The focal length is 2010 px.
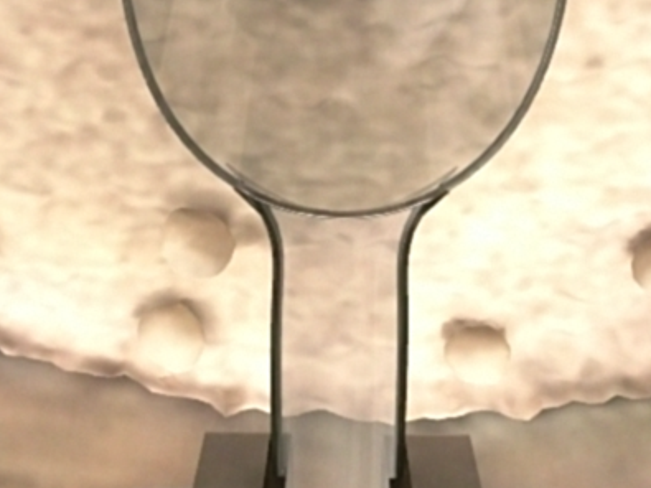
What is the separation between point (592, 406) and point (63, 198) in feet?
0.18

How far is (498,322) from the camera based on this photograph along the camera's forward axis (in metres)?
0.18

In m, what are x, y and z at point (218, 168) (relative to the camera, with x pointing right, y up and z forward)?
(-0.007, 0.005, 0.137)

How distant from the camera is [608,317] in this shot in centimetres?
17.9

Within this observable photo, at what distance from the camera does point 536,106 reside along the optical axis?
0.15 metres

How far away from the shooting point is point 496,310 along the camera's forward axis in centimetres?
17.9

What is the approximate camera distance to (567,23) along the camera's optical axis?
0.15 m

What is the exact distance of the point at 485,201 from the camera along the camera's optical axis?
0.17 m

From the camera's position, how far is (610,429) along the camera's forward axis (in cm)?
18.5

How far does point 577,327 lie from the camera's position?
0.18 meters

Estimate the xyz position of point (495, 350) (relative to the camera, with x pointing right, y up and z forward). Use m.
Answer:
(0.015, -0.010, 0.180)
